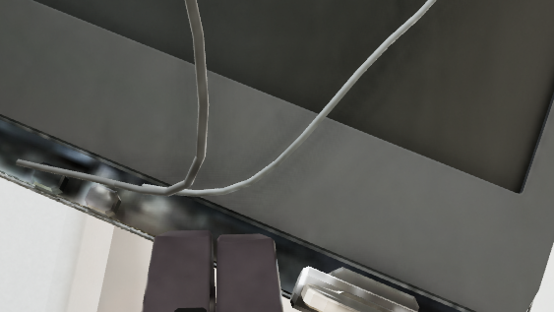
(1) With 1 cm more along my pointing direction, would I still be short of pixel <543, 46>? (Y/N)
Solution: Y
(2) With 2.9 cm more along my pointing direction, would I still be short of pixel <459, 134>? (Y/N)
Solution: N
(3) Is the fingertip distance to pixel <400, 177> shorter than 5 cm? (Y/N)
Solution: Y
